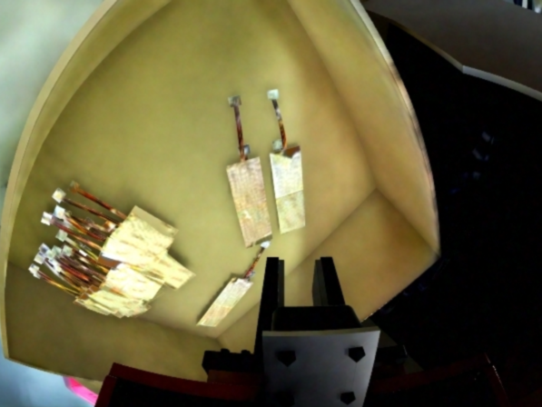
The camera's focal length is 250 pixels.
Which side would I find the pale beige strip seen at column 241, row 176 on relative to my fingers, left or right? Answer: Left
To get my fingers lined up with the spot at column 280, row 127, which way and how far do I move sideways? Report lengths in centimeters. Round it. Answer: 1 centimetre to the left
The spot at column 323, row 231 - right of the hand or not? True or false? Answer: True
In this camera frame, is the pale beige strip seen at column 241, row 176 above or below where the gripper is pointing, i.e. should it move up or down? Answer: Up
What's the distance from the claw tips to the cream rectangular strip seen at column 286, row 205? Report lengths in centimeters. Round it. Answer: 6 centimetres
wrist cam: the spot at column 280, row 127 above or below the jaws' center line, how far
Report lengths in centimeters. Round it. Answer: 7 centimetres up
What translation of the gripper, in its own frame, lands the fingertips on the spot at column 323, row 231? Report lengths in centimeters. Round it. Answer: 3 centimetres right, 3 centimetres down, 8 centimetres forward
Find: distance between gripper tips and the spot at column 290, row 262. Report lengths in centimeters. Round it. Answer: 9 centimetres
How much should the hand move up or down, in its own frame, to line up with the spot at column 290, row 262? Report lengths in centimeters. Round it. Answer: 5 centimetres down
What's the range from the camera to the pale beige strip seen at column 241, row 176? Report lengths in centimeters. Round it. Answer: 16 centimetres
